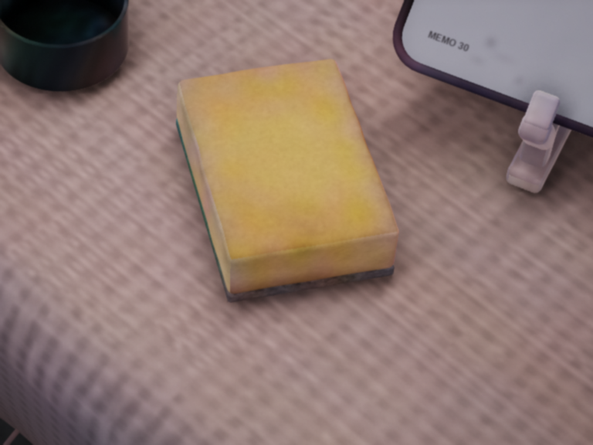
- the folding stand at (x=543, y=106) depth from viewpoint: 77.9 centimeters
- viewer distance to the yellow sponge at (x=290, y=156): 78.3 centimeters
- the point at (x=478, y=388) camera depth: 75.1 centimeters
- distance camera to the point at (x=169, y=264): 78.1 centimeters
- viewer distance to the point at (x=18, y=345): 77.6 centimeters
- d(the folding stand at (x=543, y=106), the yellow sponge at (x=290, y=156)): 10.5 centimeters
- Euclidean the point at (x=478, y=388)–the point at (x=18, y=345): 18.6 centimeters
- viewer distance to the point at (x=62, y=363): 76.1 centimeters
